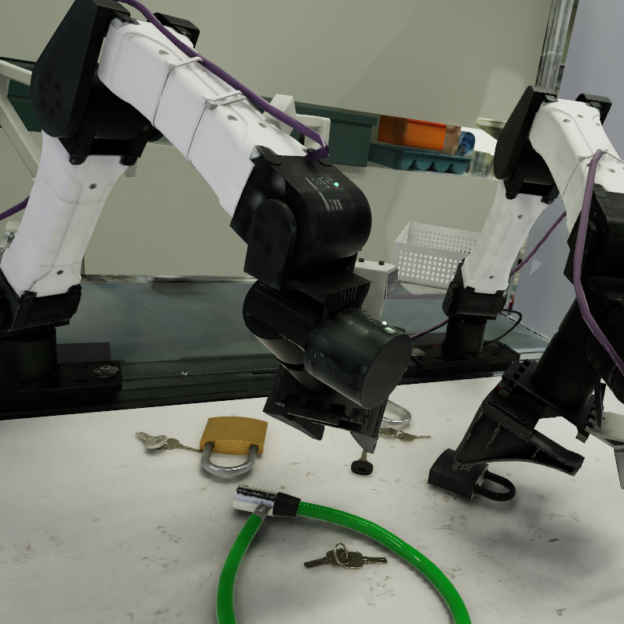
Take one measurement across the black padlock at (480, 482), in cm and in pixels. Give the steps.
Real size ≈ 9.1 cm
Opposite edges: (433, 463), (514, 496)
Size in the image = √((514 − 433)² + (496 − 463)²) = 87 px
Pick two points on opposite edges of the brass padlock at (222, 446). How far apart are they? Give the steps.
Real size ≈ 6.9 cm
Opposite edges: (199, 446), (264, 446)
Size in the image = 264 − 199 = 65 px
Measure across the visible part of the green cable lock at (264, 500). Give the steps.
Real size ≈ 6.1 cm
Opposite edges: (234, 495), (297, 507)
Size in the image = √((297 − 234)² + (507 − 495)²) = 64 px
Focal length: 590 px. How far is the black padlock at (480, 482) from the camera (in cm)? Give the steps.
Depth = focal length × real size / size in the image = 590 × 9.1 / 87 = 61.7 cm
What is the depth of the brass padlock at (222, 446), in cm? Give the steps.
Depth = focal length × real size / size in the image = 590 × 6.9 / 65 = 62.6 cm
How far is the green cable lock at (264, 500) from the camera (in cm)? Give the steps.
Depth = focal length × real size / size in the image = 590 × 6.1 / 64 = 56.2 cm
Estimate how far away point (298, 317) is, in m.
0.401
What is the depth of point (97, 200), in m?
0.562
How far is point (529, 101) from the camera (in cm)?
64.4
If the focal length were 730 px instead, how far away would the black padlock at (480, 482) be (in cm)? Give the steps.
Depth = focal length × real size / size in the image = 730 × 9.1 / 87 = 76.4 cm
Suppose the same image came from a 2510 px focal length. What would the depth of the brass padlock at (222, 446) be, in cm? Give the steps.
Depth = focal length × real size / size in the image = 2510 × 6.9 / 65 = 266.4 cm
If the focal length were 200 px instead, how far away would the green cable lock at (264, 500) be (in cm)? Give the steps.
Depth = focal length × real size / size in the image = 200 × 6.1 / 64 = 19.1 cm
